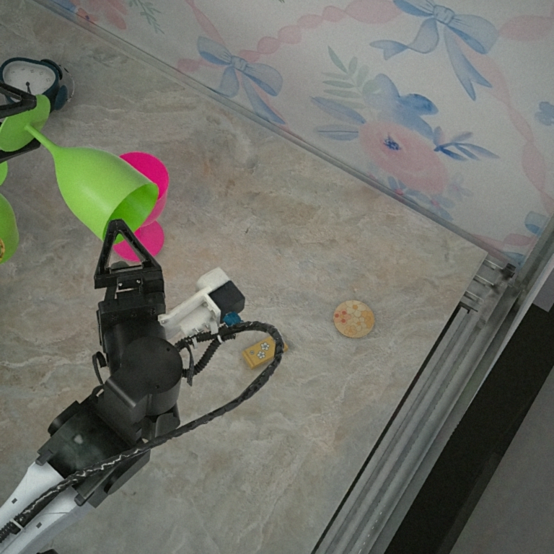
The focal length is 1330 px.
[request] Depth of the green wine glass at pixel <84, 190> from the viewer (m)? Return JSON.
[reply] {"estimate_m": 1.4}
[request] What's the 3D distance the green wine glass at pixel <84, 190> to point <241, 196> (m)? Return JSON.
[reply] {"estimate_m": 0.6}
[request] What is the distance between the camera and point <241, 196> (m)? Return JSON.
[reply] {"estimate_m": 1.9}
[request] What is the distance between the camera and point <185, 539> (m)? Return JSON.
[reply] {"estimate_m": 1.7}
